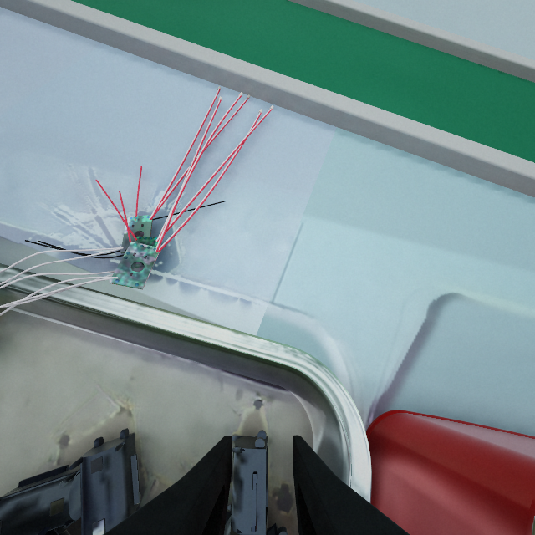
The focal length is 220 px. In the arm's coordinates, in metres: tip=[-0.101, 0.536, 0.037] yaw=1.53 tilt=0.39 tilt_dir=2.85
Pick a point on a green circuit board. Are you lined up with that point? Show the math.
Green circuit board: pixel (124, 274)
Going straight down, the gripper lands at: (260, 439)
Offset right in the picture: about -0.070 m
Offset up in the picture: about 0.073 m
Picture right, in the arm's axes = (cos(yaw), sin(yaw)) = (cos(1.53), sin(1.53)) = (0.041, 0.999)
Picture up, in the arm's axes = (-sin(yaw), cos(yaw)) = (-0.999, 0.041)
Move = offset right * picture right + offset up * picture up = -0.070 * (0.041, 0.999) + 0.073 * (-0.999, 0.041) = (-0.076, -0.067) m
Target = tip + move = (-0.101, 0.536) + (-0.076, -0.067) = (-0.177, 0.469) m
Distance to move = sqrt((-0.076)^2 + (-0.067)^2) = 0.101 m
Lined up (within 0.02 m)? 0.101 >= 0.02, so no
